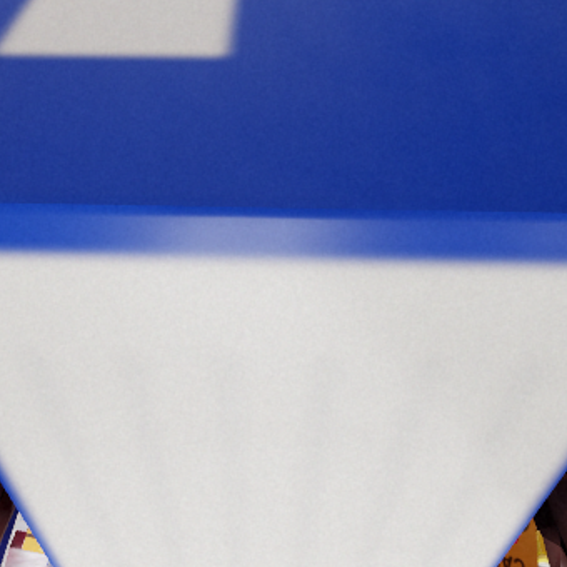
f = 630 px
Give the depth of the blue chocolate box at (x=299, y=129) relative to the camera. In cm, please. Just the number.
3.3
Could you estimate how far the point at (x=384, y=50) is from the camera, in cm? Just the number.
3.9
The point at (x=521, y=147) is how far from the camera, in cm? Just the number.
3.2
